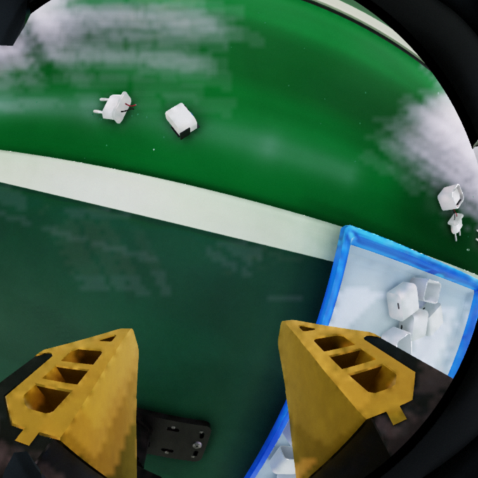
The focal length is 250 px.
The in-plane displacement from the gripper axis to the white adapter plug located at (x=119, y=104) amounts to 8.9 cm to the left and 10.8 cm up.
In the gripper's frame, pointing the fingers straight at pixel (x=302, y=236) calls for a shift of 10.8 cm to the right and 3.2 cm down.
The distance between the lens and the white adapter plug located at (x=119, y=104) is 24.2 cm.
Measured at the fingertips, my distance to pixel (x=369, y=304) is 26.1 cm.
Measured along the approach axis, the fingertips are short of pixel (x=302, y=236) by 16.3 cm.
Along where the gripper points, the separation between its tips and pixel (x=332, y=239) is 16.2 cm.
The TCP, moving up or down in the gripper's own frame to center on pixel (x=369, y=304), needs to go 10.8 cm down.
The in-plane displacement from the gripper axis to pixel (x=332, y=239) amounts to 14.6 cm to the right and 3.7 cm down.
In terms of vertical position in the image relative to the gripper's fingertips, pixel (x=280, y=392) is further down.
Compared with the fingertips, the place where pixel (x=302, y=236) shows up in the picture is higher.
